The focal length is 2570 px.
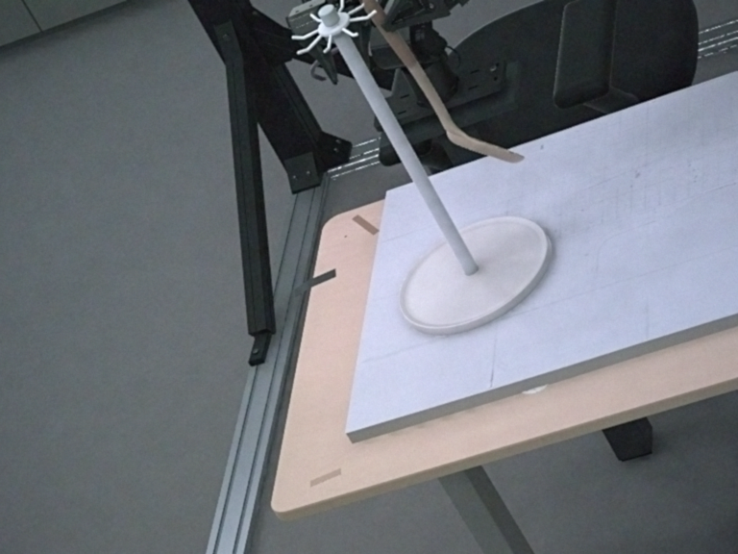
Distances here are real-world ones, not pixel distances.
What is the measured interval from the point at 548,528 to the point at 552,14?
86.5 centimetres

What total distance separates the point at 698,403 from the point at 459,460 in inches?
41.41

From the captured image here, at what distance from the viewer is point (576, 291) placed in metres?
3.172

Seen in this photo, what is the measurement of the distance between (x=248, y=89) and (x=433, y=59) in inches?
54.46

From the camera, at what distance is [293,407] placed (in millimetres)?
3297

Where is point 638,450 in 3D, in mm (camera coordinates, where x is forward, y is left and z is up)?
(3970, -417, -268)

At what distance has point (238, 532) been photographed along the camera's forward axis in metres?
4.271

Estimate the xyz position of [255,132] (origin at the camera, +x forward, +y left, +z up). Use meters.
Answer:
(4.868, 0.216, 0.274)

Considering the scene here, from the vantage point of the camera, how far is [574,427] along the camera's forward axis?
3.007m

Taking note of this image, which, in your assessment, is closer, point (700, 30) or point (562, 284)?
point (562, 284)

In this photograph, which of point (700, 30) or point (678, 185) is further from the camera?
point (700, 30)

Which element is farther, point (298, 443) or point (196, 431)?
point (196, 431)

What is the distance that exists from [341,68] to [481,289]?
70.14 inches

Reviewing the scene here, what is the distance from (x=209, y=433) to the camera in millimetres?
4585

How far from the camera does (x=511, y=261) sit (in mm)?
3265

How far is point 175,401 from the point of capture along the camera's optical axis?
15.490 feet

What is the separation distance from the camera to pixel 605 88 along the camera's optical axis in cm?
365.6
